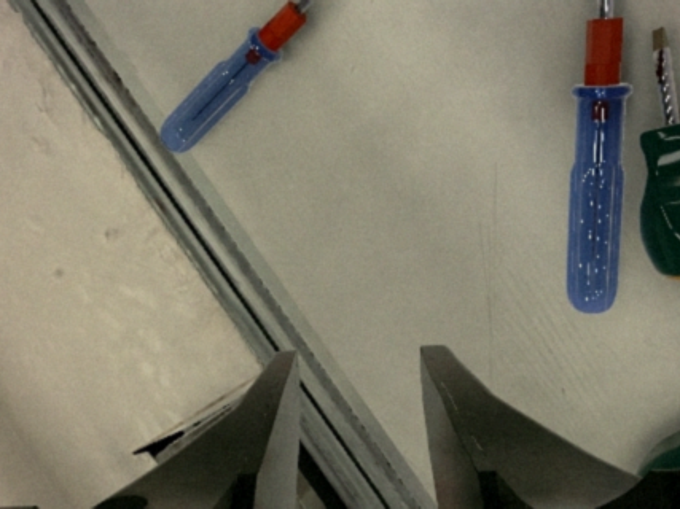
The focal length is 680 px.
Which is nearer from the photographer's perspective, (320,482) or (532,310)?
(532,310)

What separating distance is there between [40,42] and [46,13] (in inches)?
0.80

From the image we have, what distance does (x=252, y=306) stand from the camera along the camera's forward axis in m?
0.412

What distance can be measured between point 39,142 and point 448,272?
0.270 metres

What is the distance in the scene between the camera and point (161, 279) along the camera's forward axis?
419 millimetres

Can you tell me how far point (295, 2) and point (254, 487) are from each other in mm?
289

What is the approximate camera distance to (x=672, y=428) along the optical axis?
1.022ft

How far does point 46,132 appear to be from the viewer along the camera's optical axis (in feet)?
1.394

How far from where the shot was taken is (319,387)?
40.8 centimetres

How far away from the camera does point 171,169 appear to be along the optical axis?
0.410 m

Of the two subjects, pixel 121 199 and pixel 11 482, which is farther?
pixel 11 482

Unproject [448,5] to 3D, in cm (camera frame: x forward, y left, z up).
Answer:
(30.1, -4.8, 11.0)

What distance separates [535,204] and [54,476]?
0.418 metres

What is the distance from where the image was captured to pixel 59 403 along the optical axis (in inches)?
19.48

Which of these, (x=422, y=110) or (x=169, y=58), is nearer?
(x=422, y=110)

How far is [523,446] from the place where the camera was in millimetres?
90

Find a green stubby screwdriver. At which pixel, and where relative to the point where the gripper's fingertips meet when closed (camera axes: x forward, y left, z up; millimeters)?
[679,185], offset (108, -126, 47)

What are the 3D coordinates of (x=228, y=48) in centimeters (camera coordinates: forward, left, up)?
(35.5, 5.8, 10.7)
